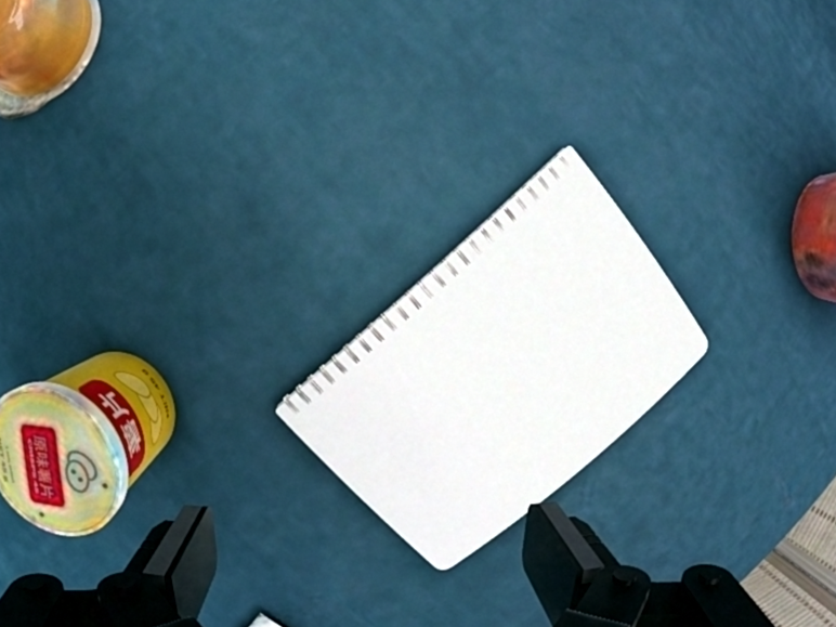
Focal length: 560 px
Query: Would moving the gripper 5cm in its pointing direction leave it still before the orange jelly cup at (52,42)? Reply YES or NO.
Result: YES
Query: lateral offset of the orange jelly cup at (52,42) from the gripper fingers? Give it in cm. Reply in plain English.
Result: The lateral shift required before the jaws line up with the orange jelly cup at (52,42) is 16.6cm left.
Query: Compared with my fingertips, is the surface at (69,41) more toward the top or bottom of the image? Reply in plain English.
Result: The surface at (69,41) is closer to the top edge than the fingertips.
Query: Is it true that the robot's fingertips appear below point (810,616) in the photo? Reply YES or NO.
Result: NO.
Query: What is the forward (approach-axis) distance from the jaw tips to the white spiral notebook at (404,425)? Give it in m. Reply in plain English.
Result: The gripper's remaining advance to be level with the white spiral notebook at (404,425) is 0.141m.
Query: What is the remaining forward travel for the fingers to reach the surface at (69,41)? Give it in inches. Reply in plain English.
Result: The fingertips would come level with the surface at (69,41) after a forward move of 5.2in.
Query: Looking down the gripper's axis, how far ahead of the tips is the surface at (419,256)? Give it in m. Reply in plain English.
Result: The along-axis distance from the fingertips to the surface at (419,256) works out to 0.149m.
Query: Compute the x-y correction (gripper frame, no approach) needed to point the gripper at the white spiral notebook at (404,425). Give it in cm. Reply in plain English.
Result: To center the white spiral notebook at (404,425) on the tool axis, the gripper moves 2.2cm right and 1.9cm down.
